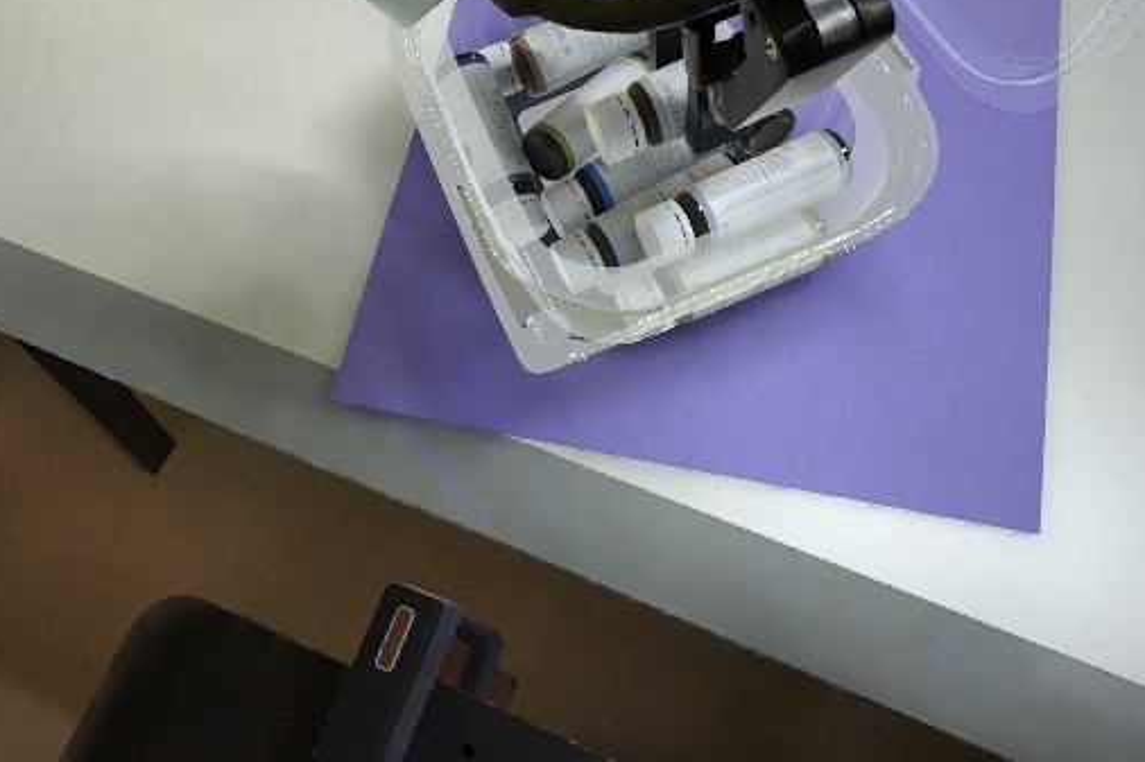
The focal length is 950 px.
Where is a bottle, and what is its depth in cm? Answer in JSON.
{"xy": [661, 114], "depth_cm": 31.0}
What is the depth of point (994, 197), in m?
0.368
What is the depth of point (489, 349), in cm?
37.5
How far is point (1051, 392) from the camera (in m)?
0.338
